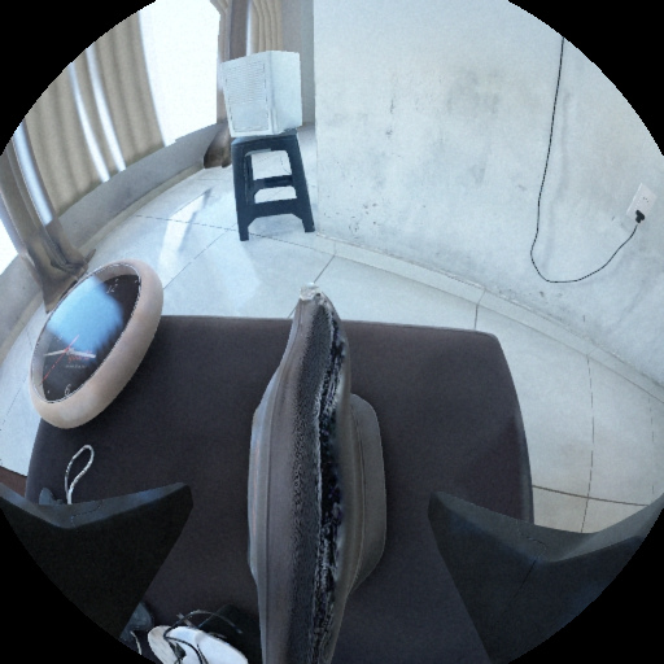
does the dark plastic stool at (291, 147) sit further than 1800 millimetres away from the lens No
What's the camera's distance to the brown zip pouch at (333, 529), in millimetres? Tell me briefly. I'd estimate 62 millimetres.
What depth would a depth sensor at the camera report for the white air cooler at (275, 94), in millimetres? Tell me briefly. The camera is 680 millimetres from the white air cooler at (275, 94).
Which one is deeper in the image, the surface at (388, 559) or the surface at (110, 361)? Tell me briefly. The surface at (110, 361) is further.
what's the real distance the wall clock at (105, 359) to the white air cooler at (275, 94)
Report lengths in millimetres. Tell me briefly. Approximately 1067 millimetres.
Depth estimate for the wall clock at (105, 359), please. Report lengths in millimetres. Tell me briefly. 178 millimetres.
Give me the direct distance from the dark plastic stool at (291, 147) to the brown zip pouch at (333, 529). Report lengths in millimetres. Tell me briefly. About 1121 millimetres apart.
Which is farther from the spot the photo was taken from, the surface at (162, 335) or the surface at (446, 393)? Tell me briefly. The surface at (162, 335).
